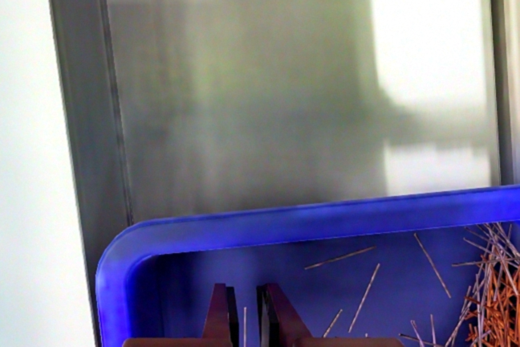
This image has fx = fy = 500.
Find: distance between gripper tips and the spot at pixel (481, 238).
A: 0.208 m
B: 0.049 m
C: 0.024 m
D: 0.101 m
D
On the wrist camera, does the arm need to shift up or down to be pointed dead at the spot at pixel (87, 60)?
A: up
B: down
A
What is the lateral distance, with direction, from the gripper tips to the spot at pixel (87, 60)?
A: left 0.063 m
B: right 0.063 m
A
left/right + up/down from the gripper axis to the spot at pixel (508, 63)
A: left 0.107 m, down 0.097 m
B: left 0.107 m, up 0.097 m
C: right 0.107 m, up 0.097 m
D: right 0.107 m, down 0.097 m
C
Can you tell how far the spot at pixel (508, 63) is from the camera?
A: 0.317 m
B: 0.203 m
B
